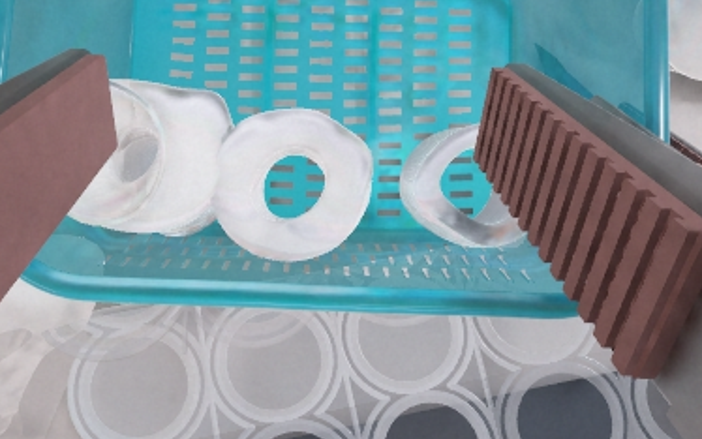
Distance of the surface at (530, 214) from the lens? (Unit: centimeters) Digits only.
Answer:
8.4
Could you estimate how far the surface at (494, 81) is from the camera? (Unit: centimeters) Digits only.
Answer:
9.6
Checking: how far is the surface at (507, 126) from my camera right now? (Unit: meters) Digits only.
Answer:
0.091
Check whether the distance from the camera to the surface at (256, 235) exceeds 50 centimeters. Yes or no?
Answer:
No
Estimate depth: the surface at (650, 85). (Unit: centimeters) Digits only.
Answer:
23.2
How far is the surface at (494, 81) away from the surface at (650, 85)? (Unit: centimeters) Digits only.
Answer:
17.3
